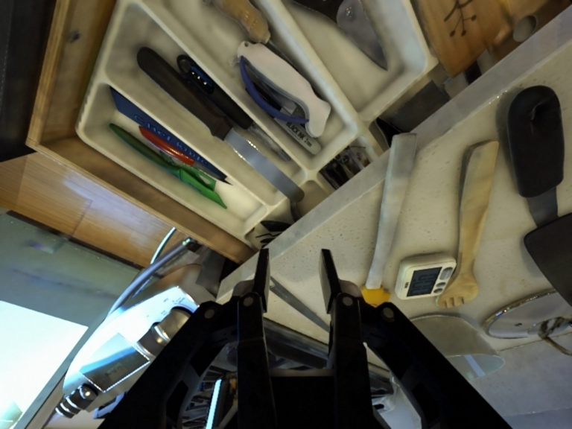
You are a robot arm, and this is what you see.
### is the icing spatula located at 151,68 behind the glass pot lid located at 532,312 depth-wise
No

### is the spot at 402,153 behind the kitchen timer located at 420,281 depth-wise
No

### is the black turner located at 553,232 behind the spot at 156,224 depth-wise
No

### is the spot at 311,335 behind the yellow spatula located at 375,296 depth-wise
Yes

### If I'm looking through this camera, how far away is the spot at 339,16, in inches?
About 8.6in

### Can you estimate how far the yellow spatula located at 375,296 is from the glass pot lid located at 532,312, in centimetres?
About 28.5cm

